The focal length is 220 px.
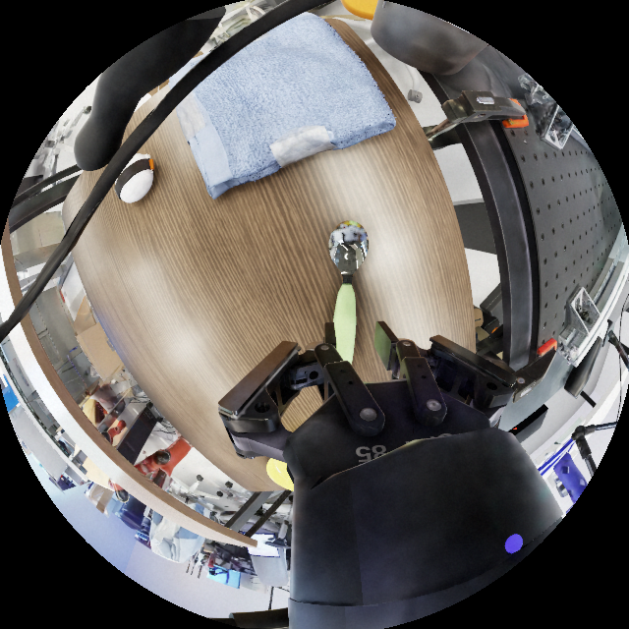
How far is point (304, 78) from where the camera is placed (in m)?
0.097

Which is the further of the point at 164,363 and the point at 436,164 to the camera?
the point at 164,363

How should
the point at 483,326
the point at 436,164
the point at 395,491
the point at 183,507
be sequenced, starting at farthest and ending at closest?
the point at 483,326
the point at 183,507
the point at 436,164
the point at 395,491

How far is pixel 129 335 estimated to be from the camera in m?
0.216

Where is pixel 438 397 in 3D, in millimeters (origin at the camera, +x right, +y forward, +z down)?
(48, 72, 32)

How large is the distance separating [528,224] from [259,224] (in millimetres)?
250

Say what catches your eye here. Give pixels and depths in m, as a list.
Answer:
- green handled spoon [353,234]: 0.168 m

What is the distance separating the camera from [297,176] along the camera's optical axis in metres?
0.157

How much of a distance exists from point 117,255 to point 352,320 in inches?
10.61

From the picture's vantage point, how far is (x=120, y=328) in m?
0.212

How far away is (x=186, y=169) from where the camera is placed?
0.493 ft

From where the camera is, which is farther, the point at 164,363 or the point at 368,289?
the point at 164,363

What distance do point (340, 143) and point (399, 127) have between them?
0.062 m

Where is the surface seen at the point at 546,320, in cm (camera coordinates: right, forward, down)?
(26.4, 15.3, 0.7)

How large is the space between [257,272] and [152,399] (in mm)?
263

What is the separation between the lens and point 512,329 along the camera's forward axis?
0.170 m

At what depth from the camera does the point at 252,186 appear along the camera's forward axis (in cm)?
16.0

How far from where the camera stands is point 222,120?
0.117 metres
